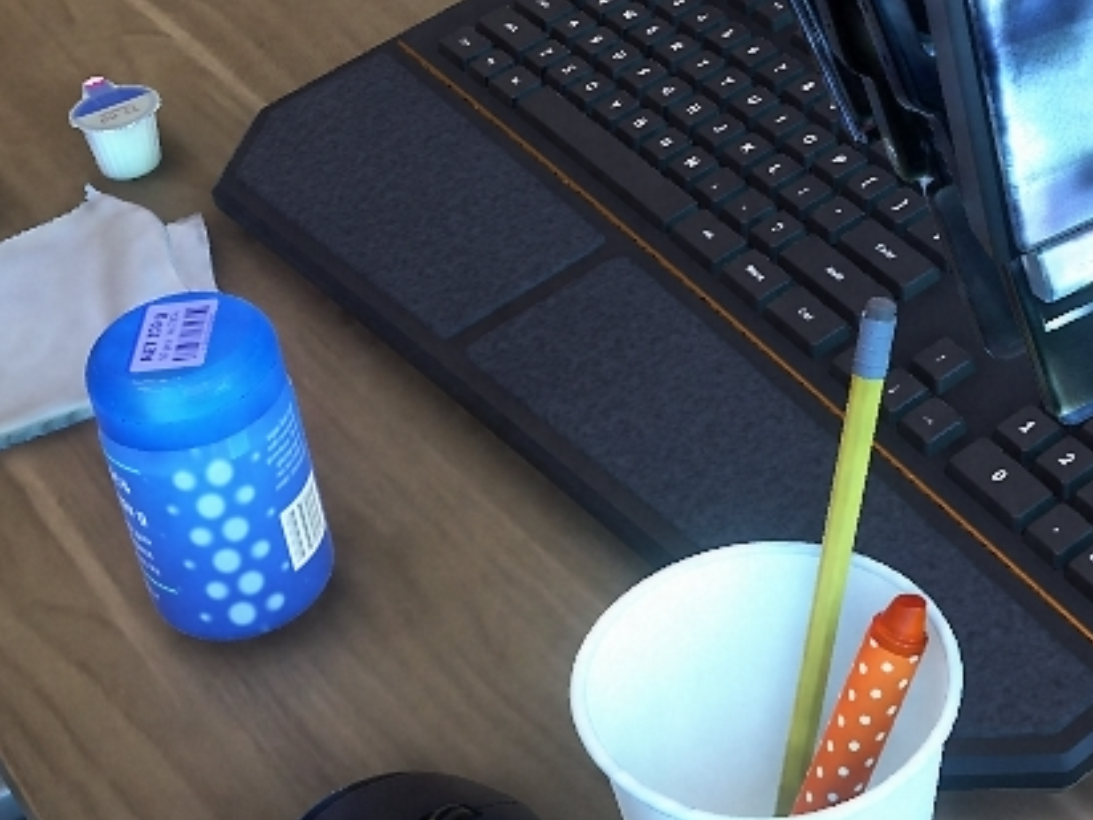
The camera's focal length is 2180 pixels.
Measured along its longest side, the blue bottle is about 108 mm.
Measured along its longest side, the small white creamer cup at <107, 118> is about 42 mm.
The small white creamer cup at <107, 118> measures 30 mm across.
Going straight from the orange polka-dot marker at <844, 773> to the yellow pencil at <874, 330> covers 106 mm.
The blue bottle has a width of 57 mm.
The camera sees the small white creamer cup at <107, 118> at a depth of 902 mm.
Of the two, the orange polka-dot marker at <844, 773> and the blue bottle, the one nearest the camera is the orange polka-dot marker.
